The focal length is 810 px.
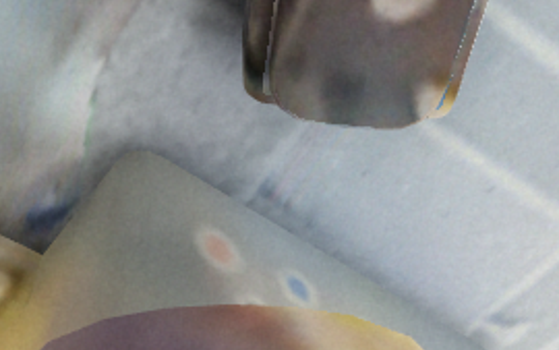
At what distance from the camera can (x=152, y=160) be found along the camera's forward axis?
0.209 m

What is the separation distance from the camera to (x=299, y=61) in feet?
0.544

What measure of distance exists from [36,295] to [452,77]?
12.0 centimetres

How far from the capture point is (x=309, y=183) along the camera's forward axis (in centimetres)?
22.3

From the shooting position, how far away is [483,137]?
0.217 m

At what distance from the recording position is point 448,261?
9.50 inches

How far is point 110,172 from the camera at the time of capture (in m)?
0.212

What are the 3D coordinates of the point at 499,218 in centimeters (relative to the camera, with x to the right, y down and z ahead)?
(6.2, 1.3, 23.2)

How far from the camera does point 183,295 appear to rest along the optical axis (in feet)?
0.587

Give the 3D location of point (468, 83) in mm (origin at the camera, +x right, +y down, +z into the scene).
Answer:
(47, -22, 208)

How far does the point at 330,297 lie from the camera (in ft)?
0.722

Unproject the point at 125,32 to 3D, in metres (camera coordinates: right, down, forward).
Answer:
(-0.037, -0.033, 0.194)

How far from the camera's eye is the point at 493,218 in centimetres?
23.2
